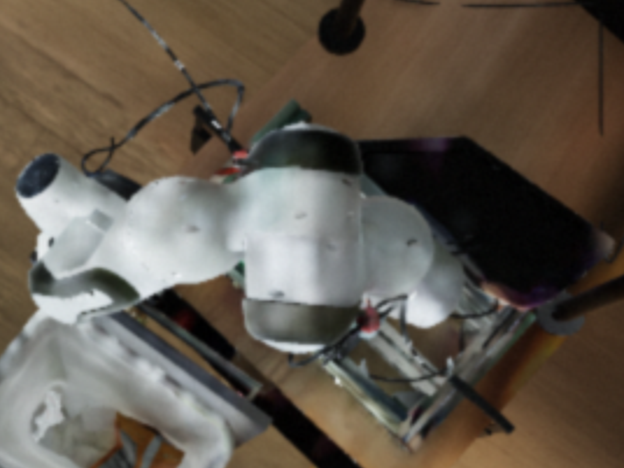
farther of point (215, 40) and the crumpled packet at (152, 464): Point (215, 40).
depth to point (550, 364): 263cm.
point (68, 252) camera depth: 140cm.
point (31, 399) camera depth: 212cm.
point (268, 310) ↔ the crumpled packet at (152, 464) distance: 104cm.
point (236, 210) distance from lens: 113cm.
